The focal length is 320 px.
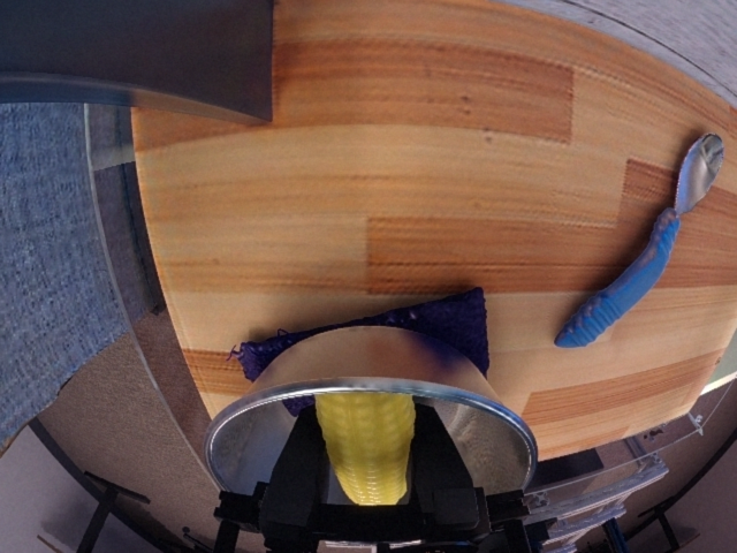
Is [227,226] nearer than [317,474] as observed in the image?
No

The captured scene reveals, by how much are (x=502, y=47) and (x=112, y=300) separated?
0.624 feet

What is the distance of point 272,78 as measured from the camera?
3.33 inches

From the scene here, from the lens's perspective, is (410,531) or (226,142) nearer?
(410,531)

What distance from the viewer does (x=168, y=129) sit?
90 millimetres

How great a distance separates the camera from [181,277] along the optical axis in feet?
0.376

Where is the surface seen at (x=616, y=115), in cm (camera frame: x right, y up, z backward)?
(9.4, 6.1, -8.4)

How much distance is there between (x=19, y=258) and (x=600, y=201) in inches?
8.67

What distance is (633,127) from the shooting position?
0.085 metres

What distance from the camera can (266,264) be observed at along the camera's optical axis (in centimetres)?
11.2

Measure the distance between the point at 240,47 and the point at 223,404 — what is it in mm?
156

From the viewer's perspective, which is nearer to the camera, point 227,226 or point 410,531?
point 410,531

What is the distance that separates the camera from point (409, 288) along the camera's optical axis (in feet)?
0.380

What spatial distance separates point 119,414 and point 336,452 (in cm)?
146.6

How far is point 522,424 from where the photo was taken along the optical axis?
2.89 inches

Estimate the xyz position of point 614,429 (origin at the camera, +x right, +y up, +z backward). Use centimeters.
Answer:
(17.8, -11.1, -16.5)

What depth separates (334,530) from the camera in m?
0.072
